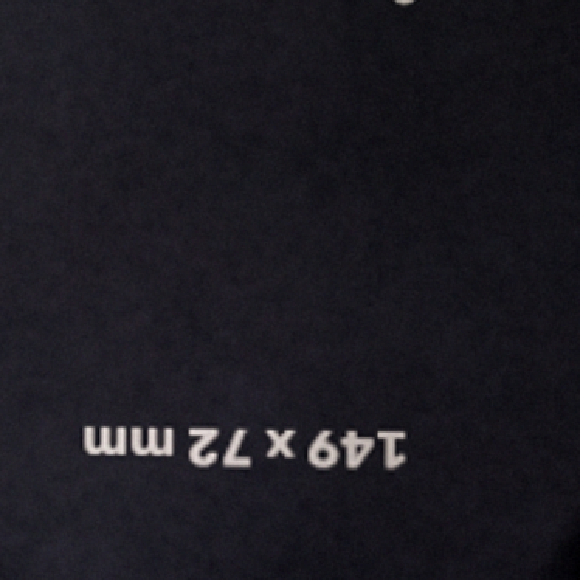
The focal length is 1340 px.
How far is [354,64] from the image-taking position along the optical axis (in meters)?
0.128

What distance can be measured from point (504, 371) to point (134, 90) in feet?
0.146

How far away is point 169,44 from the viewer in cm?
12.8

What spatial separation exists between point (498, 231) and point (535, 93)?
0.045 ft

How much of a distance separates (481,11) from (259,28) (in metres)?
0.021

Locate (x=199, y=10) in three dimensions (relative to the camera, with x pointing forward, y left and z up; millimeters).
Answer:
(128, 9, 27)

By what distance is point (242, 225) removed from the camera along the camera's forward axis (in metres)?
0.129

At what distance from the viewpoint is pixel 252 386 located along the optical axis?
0.130 m

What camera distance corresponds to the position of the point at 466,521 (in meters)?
0.130

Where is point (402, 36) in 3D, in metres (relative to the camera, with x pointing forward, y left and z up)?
(0.127, -0.011, 0.024)

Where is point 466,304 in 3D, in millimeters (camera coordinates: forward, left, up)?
(129, -17, -1)

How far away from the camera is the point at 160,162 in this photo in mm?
129

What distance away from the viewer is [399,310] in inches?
5.09

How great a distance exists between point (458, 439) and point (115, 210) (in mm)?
39

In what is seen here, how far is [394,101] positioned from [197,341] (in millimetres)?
30

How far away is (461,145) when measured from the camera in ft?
0.420

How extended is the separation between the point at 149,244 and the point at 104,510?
0.026 m

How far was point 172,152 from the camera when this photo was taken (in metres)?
0.129
